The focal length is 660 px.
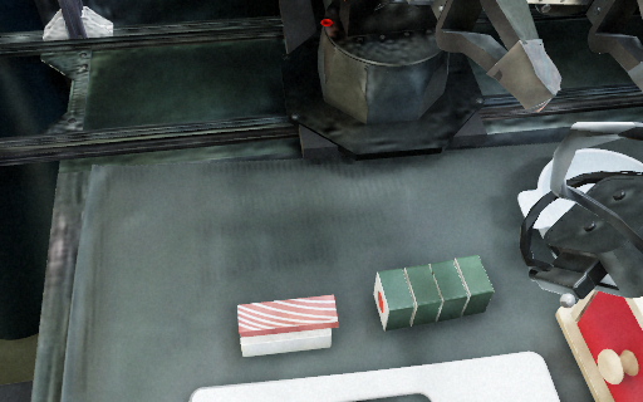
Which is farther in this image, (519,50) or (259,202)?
(259,202)

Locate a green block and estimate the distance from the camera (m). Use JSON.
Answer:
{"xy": [425, 314], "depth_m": 0.530}

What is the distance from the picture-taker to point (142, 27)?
75.8 centimetres

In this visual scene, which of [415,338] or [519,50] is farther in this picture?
[415,338]

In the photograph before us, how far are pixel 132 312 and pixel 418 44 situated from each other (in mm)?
352

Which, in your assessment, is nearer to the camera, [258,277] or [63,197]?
[258,277]

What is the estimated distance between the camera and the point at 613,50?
0.373 metres

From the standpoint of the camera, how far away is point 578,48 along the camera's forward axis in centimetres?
78.3

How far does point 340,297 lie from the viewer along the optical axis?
0.560 m

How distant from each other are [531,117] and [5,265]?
36.05 inches

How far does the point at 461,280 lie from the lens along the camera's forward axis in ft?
1.740

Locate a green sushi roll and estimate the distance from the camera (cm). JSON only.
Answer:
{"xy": [446, 275], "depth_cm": 53.3}

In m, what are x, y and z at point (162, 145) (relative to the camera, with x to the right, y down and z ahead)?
(-0.160, -0.056, 0.661)

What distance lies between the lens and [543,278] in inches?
10.84

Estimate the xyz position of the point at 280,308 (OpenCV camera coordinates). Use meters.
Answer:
(-0.032, 0.084, 0.514)

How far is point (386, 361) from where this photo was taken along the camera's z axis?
0.525 m

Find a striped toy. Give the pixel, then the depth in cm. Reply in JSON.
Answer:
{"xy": [271, 317], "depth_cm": 50.9}

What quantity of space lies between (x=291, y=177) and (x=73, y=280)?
0.220 meters

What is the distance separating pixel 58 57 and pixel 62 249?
0.271 m

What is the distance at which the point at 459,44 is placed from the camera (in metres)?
0.345
